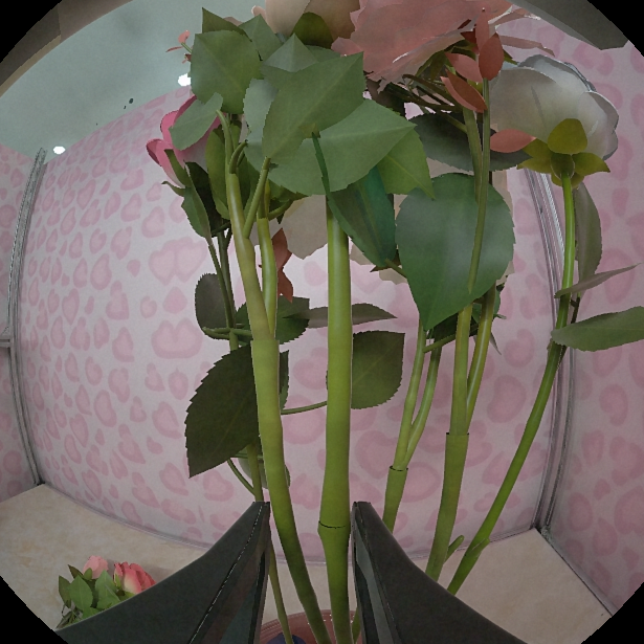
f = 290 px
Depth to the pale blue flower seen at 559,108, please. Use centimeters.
6.3 cm
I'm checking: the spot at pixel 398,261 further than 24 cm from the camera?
no
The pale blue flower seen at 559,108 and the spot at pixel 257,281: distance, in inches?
5.4 in
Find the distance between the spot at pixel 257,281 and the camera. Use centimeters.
7.0 cm
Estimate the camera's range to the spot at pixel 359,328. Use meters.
0.376 m
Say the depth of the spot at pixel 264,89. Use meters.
0.068 m
